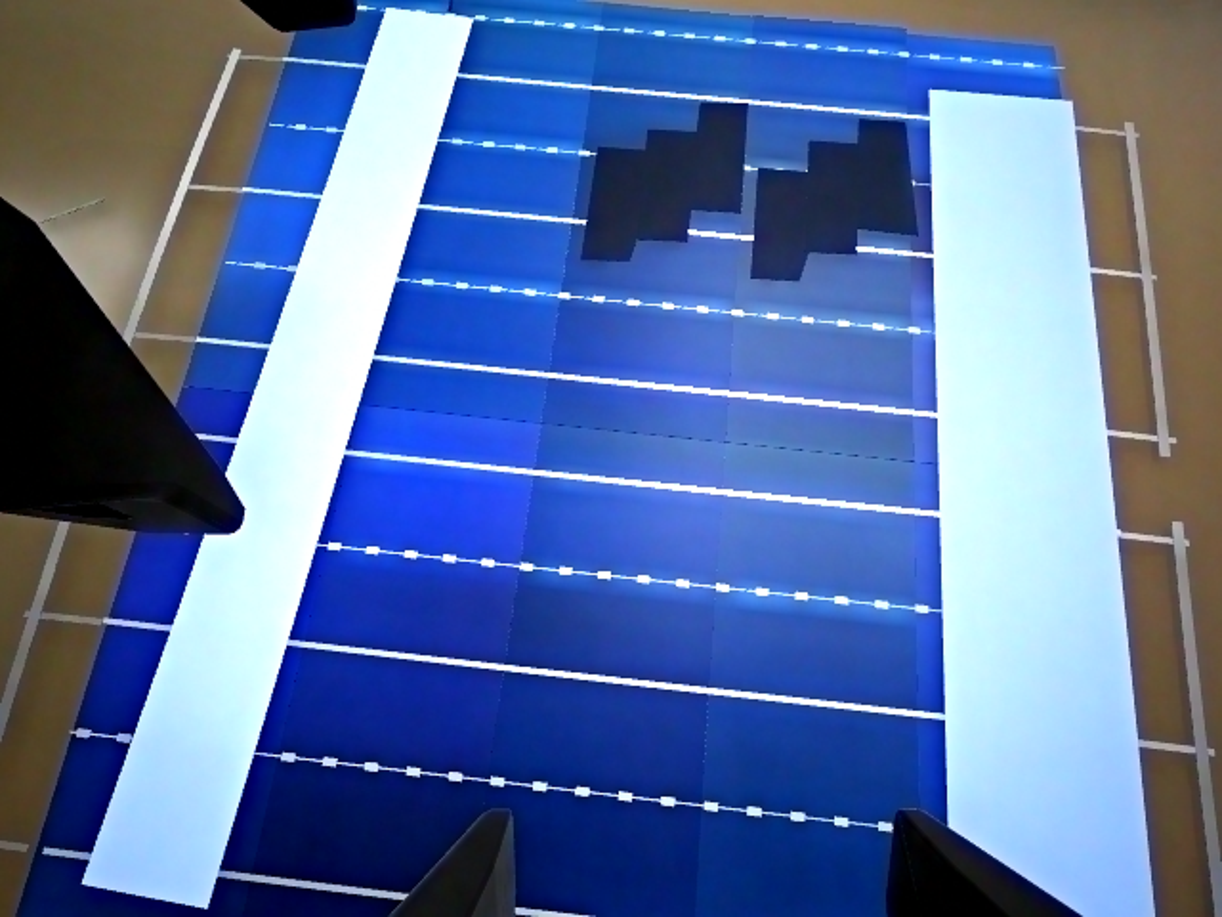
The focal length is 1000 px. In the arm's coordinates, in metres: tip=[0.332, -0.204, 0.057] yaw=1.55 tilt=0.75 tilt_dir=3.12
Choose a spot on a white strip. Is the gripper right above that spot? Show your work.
White strip: pixel (260, 575)
Going straight down, the gripper lands at: (679, 867)
Error right in the image ~ -0.071 m
Error up in the image ~ 0.048 m
Image right, in the arm's axes = (cos(yaw), sin(yaw)) = (cos(1.55), sin(1.55)) = (0.021, 1.000)
Image up, in the arm's axes = (-sin(yaw), cos(yaw)) = (-1.000, 0.021)
Move = error right * image right + error up * image up = -0.071 * (0.021, 1.000) + 0.048 * (-1.000, 0.021) = (-0.049, -0.070) m
Goal = tip + move = (0.332, -0.204) + (-0.049, -0.070) = (0.283, -0.274) m
Length of the move = sqrt((-0.049)**2 + (-0.070)**2) = 0.085 m
Lined up (within 0.02 m)? 0.085 >= 0.02, so no
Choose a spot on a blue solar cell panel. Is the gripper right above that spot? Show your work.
Blue solar cell panel: pixel (716, 566)
Going straight down, the gripper lands at: (679, 867)
Error right in the image ~ 0.008 m
Error up in the image ~ 0.049 m
Image right, in the arm's axes = (cos(yaw), sin(yaw)) = (cos(1.55), sin(1.55)) = (0.021, 1.000)
Image up, in the arm's axes = (-sin(yaw), cos(yaw)) = (-1.000, 0.021)
Move = error right * image right + error up * image up = 0.008 * (0.021, 1.000) + 0.049 * (-1.000, 0.021) = (-0.049, 0.009) m
Goal = tip + move = (0.332, -0.204) + (-0.049, 0.009) = (0.283, -0.195) m
Length of the move = sqrt((-0.049)**2 + 0.009**2) = 0.050 m
Lined up (within 0.02 m)? 0.050 >= 0.02, so no
